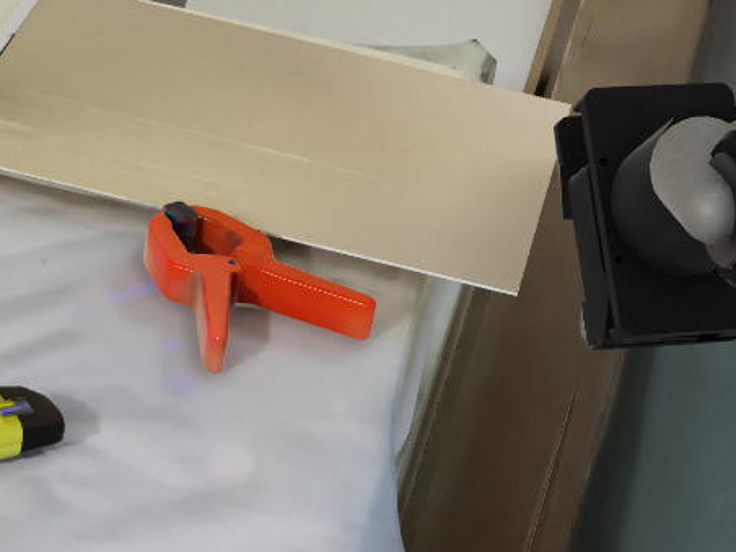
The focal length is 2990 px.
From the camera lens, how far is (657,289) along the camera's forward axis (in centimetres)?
117.5

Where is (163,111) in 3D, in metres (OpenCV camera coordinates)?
(-0.103, -0.083, 1.504)

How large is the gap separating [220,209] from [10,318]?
138 millimetres

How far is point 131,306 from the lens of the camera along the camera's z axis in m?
1.364

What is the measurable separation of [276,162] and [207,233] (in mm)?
87

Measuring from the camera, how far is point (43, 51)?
60.55 inches

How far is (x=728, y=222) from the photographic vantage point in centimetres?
107.1

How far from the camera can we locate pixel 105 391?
1.300 metres

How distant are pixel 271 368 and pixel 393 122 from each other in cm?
23.8

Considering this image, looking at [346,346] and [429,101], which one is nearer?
[346,346]

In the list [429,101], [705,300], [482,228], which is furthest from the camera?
[429,101]

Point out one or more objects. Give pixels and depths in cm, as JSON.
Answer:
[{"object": "beige board", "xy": [171, 111], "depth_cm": 150.6}, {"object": "orange spring clamp", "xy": [230, 241], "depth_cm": 139.7}]

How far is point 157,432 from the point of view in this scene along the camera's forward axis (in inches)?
50.40

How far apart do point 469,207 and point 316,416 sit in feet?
0.658

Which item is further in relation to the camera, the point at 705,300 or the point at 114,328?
the point at 114,328

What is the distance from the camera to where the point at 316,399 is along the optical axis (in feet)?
4.344

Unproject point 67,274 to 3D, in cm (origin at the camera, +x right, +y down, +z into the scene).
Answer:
(-13.8, -0.1, 137.9)

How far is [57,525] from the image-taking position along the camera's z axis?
1.210 meters
